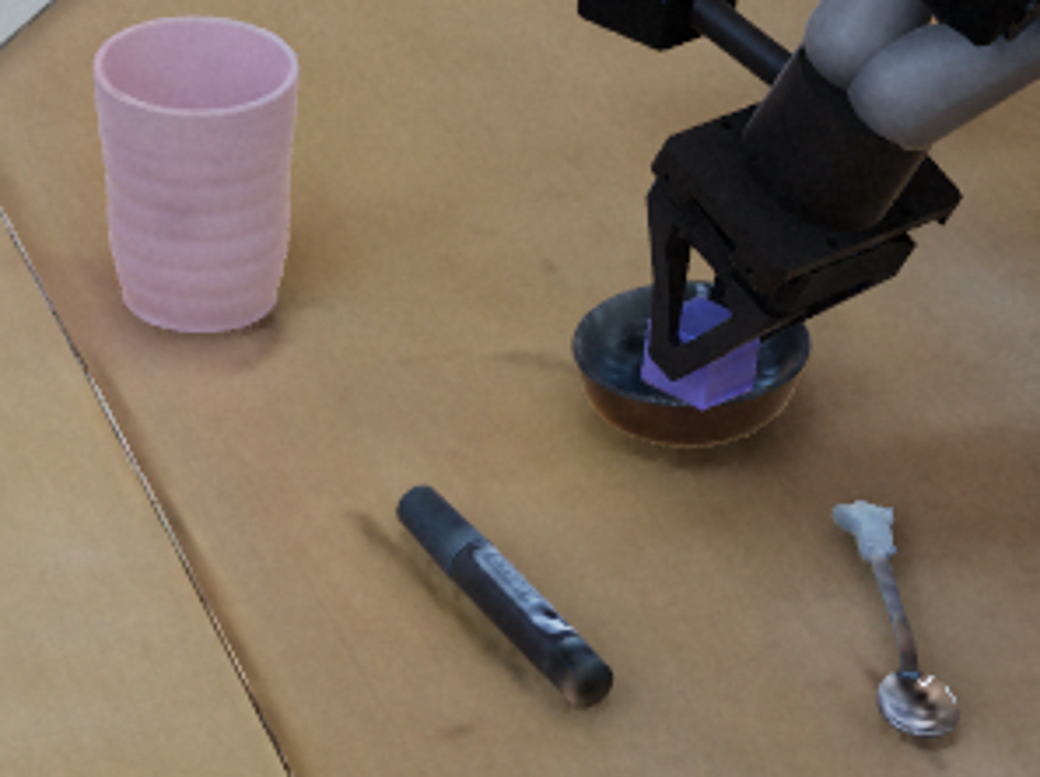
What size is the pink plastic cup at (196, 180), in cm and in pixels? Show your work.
Physical size ≈ 12.1 cm
Opposite edges: (196, 18), (196, 332)
Size in the image = 332 - 18 = 314 px
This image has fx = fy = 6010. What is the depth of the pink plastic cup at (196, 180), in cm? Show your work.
Depth = focal length * physical size / size in the image = 6010 * 12.1 / 314 = 231.6 cm
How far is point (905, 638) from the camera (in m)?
2.098
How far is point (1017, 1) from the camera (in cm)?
200.1
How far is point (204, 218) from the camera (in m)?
2.264
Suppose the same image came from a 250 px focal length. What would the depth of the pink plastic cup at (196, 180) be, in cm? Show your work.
Depth = focal length * physical size / size in the image = 250 * 12.1 / 314 = 9.6 cm
